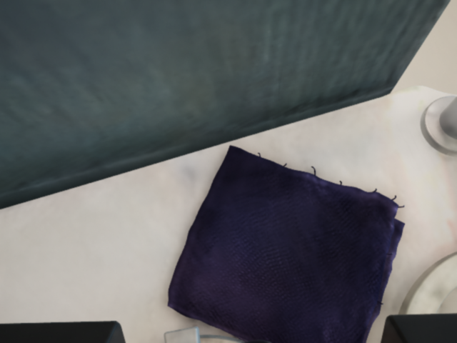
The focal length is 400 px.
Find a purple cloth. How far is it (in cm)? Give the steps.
Pixel: (322, 261)
Opposite edges: (192, 224), (384, 290)
Size in pixels = sqrt((384 - 192)**2 + (290 - 224)**2) = 203 px
Actual size ~ 11.4 cm
Depth = focal length * actual size / size in pixels = 400 * 11.4 / 203 = 22.5 cm
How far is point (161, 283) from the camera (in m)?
0.231
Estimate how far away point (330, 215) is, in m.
0.234
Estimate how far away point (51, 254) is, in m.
0.240
